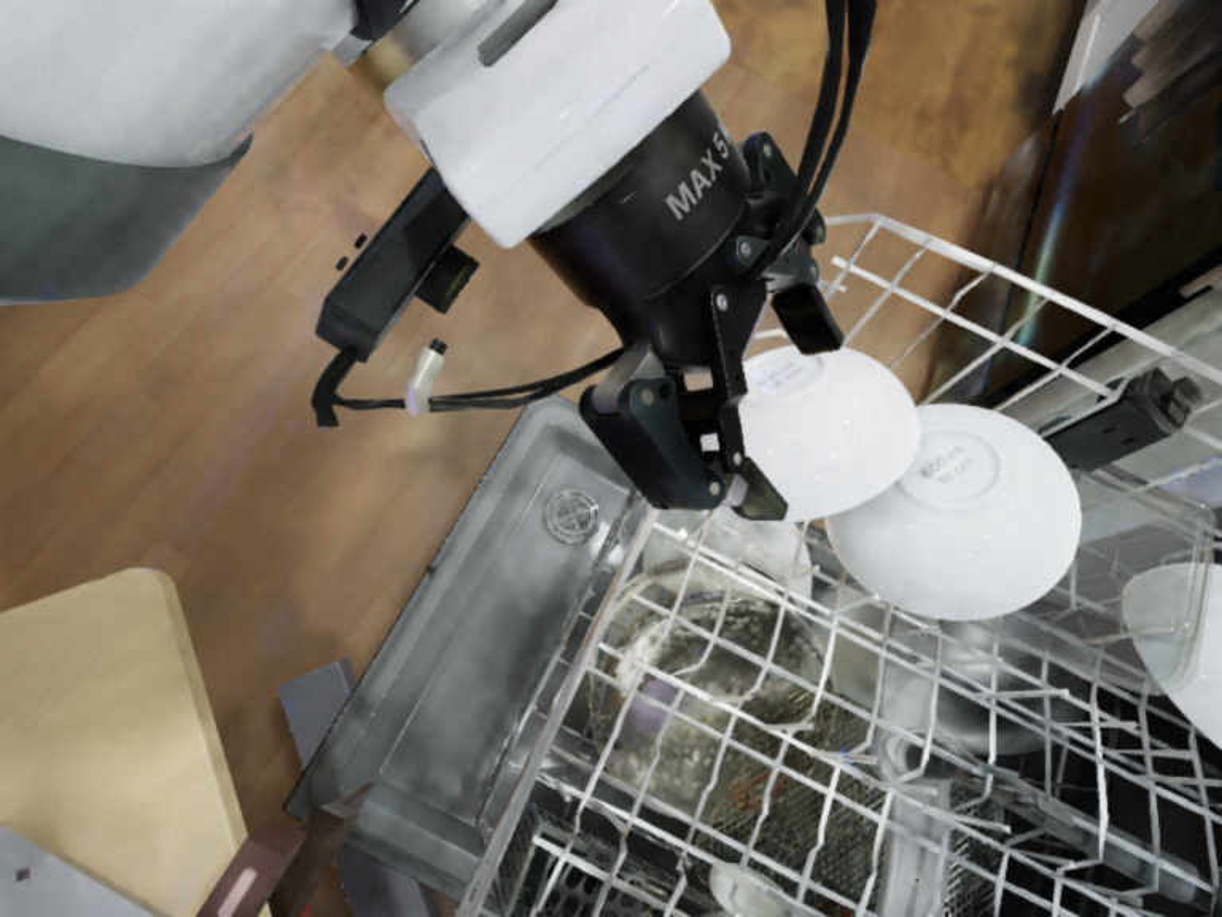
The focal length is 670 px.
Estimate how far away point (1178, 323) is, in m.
0.76
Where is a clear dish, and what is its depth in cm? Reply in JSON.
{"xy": [1141, 621], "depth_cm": 42.0}
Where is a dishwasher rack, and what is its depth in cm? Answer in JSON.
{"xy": [529, 707], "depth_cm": 64.4}
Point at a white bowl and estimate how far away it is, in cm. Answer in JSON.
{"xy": [1001, 521], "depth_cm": 42.3}
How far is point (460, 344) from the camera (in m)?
1.19
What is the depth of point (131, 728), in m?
0.30
